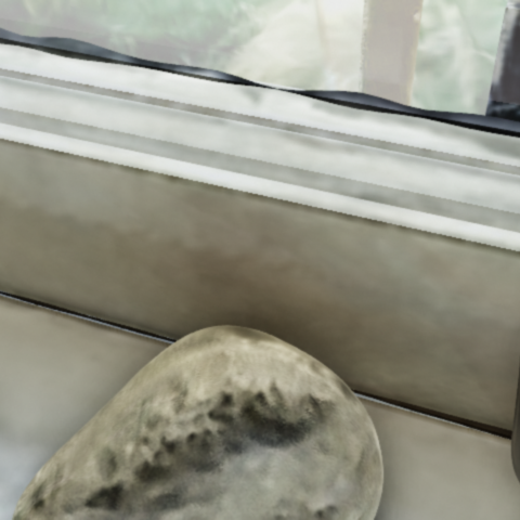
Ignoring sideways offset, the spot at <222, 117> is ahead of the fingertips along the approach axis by 1 in.
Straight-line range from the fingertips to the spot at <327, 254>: 1 in.
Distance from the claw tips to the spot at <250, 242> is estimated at 1 in.
